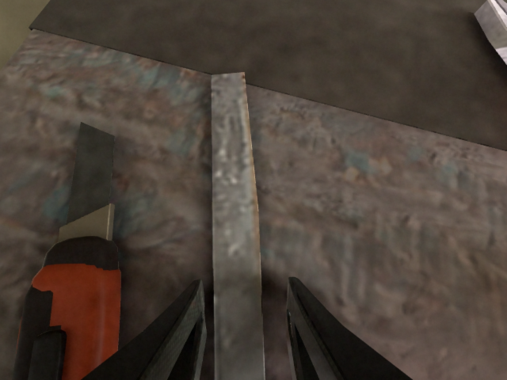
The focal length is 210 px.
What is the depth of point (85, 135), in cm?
10.9
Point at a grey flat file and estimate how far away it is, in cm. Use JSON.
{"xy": [239, 302], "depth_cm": 9.3}
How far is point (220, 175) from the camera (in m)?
0.109
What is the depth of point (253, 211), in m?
0.104
